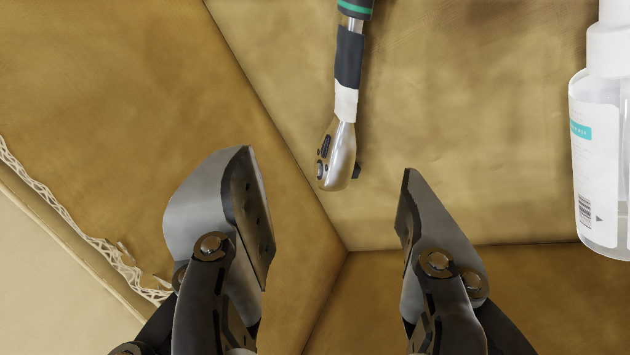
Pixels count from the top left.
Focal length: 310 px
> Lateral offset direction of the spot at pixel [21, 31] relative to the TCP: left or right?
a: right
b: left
b: left
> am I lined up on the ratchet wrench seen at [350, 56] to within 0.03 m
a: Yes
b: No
a: Yes
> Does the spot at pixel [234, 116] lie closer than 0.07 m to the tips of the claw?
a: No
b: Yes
a: No
